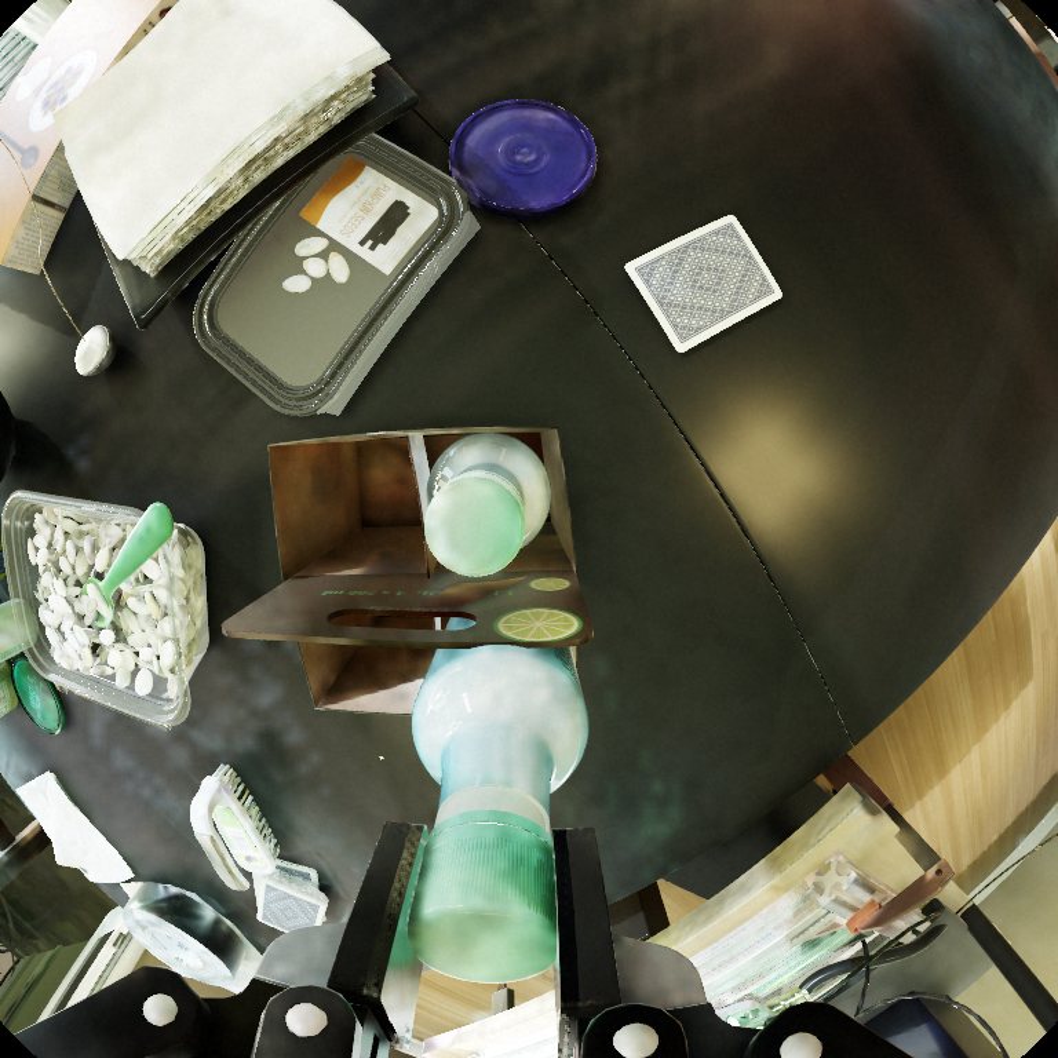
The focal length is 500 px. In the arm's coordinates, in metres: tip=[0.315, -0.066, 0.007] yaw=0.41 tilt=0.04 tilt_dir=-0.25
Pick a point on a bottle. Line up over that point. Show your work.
Bottle: at (482, 732)
Going straight down, the gripper lands at: (493, 827)
Error right in the picture ≈ -0.002 m
Error up in the picture ≈ 0.012 m
Picture right, in the arm's axes = (cos(yaw), sin(yaw)) = (cos(0.41), sin(0.41)) = (0.917, 0.399)
Picture up, in the arm's axes = (-sin(yaw), cos(yaw)) = (-0.399, 0.917)
Move = error right × picture right + error up × picture up = -0.002 × (0.917, 0.399) + 0.012 × (-0.399, 0.917) = (-0.007, 0.010) m
New position = tip + move = (0.315, -0.066) + (-0.007, 0.010) = (0.308, -0.056) m
Distance to move = √((-0.007)² + 0.010²) = 0.012 m
Lined up already (within 0.02 m)? 0.012 < 0.02, so yes
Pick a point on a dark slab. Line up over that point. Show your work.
Dark slab: at (223, 229)
Going straight down, the gripper lands at: (493, 827)
Error right in the picture ≈ -0.166 m
Error up in the picture ≈ 0.206 m
Picture right, in the arm's axes = (cos(yaw), sin(yaw)) = (cos(0.41), sin(0.41)) = (0.917, 0.399)
Picture up, in the arm's axes = (-sin(yaw), cos(yaw)) = (-0.399, 0.917)
Move = error right × picture right + error up × picture up = -0.166 × (0.917, 0.399) + 0.206 × (-0.399, 0.917) = (-0.234, 0.123) m
New position = tip + move = (0.315, -0.066) + (-0.234, 0.123) = (0.081, 0.057) m
Distance to move = √((-0.234)² + 0.123²) = 0.264 m
Lined up already (within 0.02 m)? 0.264 ≥ 0.02, so no
